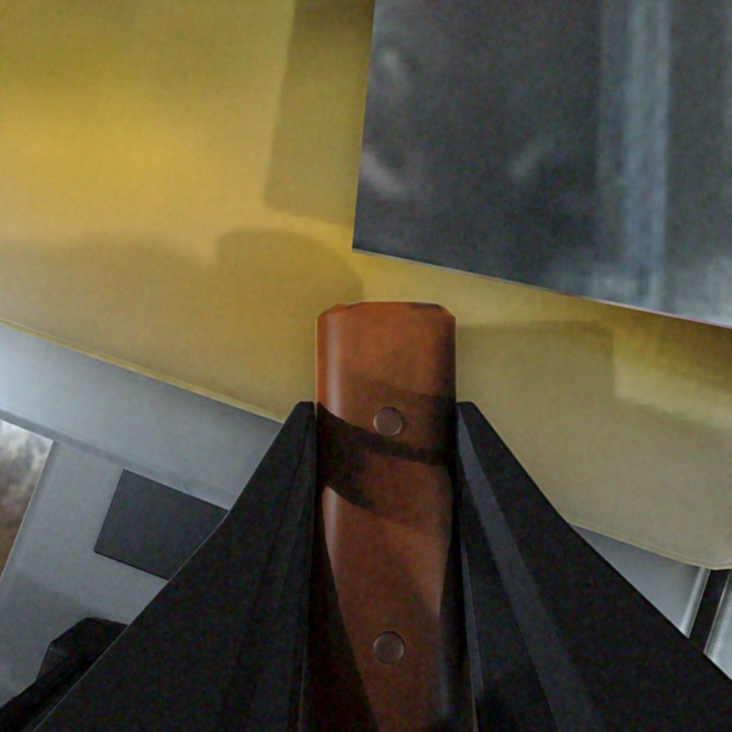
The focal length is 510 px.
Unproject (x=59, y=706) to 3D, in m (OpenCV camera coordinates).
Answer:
(-0.026, 0.029, 0.044)

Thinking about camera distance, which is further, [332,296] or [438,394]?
[332,296]

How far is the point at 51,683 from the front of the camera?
2.015ft

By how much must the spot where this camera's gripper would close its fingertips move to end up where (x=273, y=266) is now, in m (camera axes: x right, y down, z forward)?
(-0.027, -0.036, 0.028)

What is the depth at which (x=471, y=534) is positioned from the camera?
8.9cm

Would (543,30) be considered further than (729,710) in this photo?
Yes

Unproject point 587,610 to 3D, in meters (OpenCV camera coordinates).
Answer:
(0.023, 0.025, 0.052)

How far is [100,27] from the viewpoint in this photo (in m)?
0.14

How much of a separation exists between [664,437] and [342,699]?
92 millimetres

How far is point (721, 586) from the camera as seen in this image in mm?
138

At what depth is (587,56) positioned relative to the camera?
0.11m

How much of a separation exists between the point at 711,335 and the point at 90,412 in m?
0.17

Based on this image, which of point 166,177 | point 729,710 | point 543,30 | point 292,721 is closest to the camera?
point 729,710

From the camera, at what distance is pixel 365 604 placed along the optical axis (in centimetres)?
8.8

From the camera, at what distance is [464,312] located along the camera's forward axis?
12.6 cm

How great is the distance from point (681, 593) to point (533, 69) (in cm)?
13.6

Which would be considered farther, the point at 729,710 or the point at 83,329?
the point at 83,329

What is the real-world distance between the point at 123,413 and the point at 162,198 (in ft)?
0.20

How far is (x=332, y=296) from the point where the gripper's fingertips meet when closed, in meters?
0.04

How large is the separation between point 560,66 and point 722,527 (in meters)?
0.11

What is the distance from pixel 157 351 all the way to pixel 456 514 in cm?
8.3

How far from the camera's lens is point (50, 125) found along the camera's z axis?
0.13 m

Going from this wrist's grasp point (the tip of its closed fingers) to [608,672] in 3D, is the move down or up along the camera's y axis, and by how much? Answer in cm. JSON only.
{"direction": "down", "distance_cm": 1.7}

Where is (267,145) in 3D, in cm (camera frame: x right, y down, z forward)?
(-2.5, -5.6, 13.1)

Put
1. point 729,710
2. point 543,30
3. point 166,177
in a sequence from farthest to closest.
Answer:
1. point 166,177
2. point 543,30
3. point 729,710

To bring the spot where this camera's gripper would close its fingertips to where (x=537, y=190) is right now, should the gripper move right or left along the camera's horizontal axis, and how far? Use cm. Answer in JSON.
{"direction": "right", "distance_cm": 3.2}

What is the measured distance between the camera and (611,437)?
123mm
